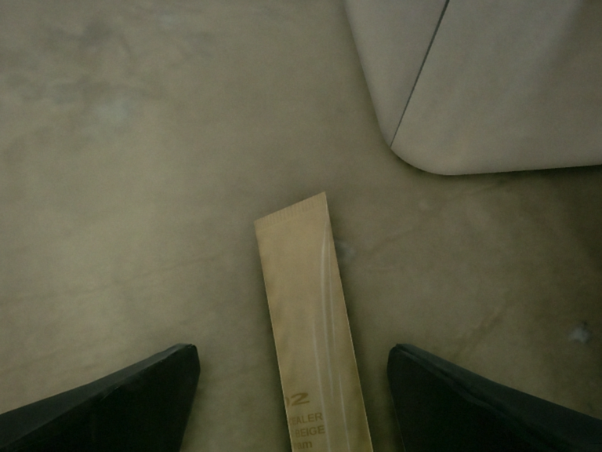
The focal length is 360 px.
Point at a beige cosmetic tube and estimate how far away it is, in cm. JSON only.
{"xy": [304, 378], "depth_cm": 9.6}
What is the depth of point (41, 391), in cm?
10.7
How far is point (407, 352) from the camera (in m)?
0.090
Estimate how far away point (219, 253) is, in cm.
12.7
